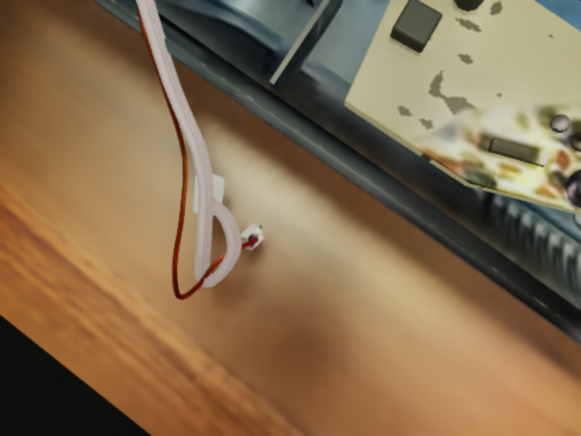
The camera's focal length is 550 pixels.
the depth at the spot at pixel [453, 57]? Use m. Digits only.
0.180

Looking at this photo, what's the depth of the spot at pixel [353, 97]? Use m. Digits only.
0.181

How far away from the viewer does the spot at pixel [461, 21] sit? Use m. Digits only.
0.180

Which is further into the scene, the spot at pixel [321, 92] or the spot at pixel [205, 278]?
spot at pixel [321, 92]

